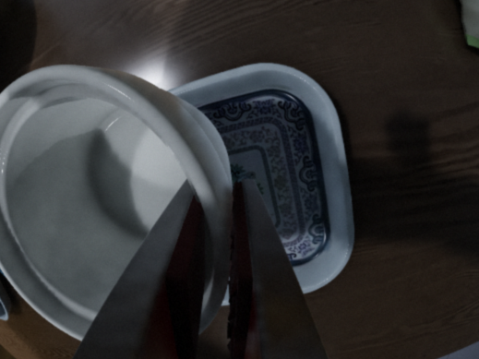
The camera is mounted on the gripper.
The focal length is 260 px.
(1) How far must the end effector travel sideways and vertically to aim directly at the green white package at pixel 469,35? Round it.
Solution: Right by 7 inches, up by 4 inches
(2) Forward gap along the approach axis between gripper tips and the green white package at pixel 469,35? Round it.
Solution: Around 3 inches
